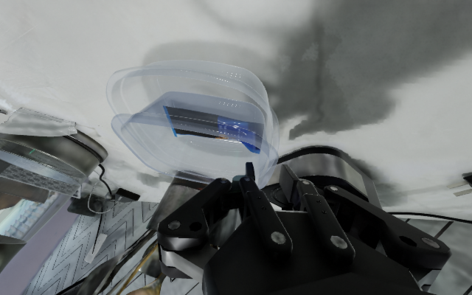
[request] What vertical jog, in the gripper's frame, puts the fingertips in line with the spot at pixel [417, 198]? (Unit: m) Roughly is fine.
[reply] down by 0.09 metres
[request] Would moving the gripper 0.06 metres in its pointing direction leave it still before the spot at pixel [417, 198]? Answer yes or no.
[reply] yes
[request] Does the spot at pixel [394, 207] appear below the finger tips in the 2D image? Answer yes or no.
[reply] yes
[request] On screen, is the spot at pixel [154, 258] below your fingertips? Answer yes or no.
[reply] yes
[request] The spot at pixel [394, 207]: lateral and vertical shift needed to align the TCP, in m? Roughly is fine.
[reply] right by 0.29 metres, down by 0.14 metres
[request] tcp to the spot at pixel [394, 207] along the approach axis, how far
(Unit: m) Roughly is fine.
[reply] approximately 0.12 metres
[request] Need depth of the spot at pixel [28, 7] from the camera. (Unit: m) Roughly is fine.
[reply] approximately 0.13 metres
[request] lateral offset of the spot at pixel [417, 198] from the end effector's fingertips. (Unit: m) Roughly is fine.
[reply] right by 0.28 metres
